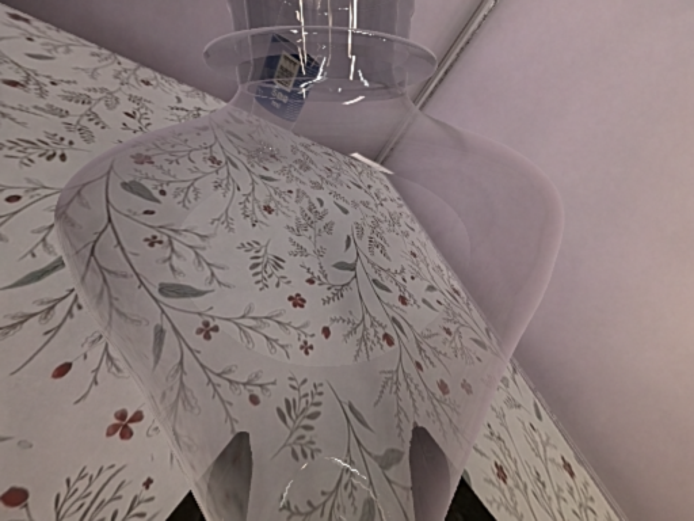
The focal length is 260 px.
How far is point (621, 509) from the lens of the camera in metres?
0.301

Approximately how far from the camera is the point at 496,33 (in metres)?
0.477

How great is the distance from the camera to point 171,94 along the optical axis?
0.362 m

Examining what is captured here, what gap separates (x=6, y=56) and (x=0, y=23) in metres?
0.072

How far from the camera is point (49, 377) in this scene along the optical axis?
0.128 metres

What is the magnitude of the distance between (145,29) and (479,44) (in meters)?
0.572

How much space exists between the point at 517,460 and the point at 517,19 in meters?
0.662

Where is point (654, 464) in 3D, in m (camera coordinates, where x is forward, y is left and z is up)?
(0.286, -0.341, -0.226)

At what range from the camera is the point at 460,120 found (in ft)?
1.701

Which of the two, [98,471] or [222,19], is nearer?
[98,471]

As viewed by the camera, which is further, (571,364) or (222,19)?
(222,19)

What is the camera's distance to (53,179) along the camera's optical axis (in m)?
0.194

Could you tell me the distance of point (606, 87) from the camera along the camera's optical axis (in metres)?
0.348

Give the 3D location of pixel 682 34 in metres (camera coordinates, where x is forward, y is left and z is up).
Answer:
(0.301, -0.392, 0.263)

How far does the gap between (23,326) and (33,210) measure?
0.288ft

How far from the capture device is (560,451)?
302mm

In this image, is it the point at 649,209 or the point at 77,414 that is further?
the point at 649,209
